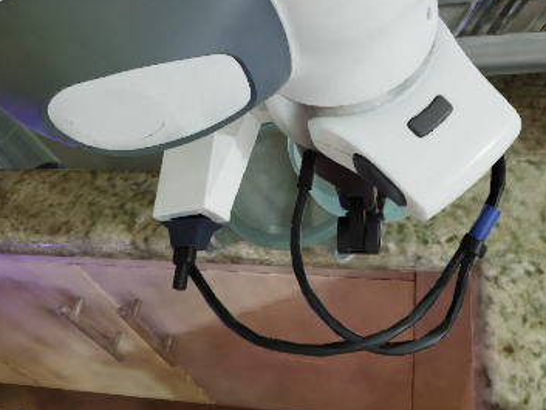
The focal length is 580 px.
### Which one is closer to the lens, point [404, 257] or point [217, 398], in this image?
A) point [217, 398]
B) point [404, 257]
B) point [404, 257]

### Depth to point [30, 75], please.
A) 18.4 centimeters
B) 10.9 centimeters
A) 18.4 centimeters

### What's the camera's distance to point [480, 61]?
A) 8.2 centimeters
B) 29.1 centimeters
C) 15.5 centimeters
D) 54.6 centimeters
D) 54.6 centimeters

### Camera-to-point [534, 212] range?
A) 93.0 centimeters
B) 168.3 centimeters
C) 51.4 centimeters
C) 51.4 centimeters

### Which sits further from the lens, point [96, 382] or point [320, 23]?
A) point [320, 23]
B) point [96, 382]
B) point [96, 382]

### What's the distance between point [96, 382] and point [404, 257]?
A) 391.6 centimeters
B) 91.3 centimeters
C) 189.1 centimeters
B) 91.3 centimeters

